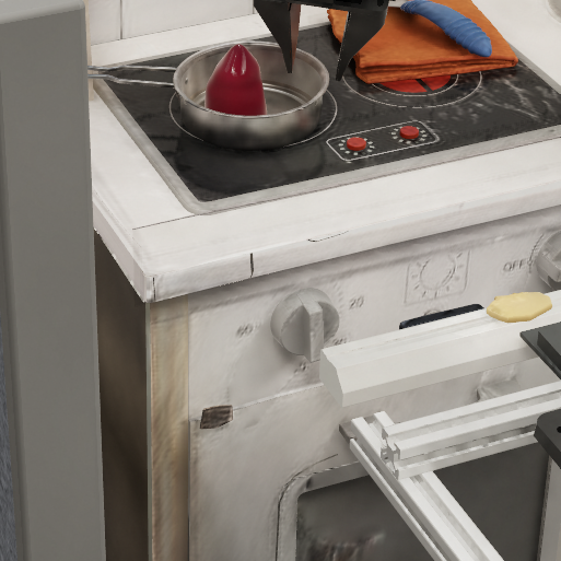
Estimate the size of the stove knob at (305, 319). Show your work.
True size ~ 4.1 cm
Edge pixels: (287, 350), (322, 292)
Size in the image = sqrt((322 - 287)**2 + (350 - 292)**2) = 68 px
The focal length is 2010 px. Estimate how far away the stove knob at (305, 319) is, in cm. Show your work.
Distance from the camera = focal length * true size / size in the image = 2010 * 4.1 / 68 = 121.2 cm
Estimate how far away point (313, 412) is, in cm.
124.8
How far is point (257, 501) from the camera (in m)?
1.270
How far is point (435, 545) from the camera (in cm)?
99.3
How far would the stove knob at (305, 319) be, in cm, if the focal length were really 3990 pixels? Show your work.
Distance from the camera = focal length * true size / size in the image = 3990 * 4.1 / 68 = 240.6 cm
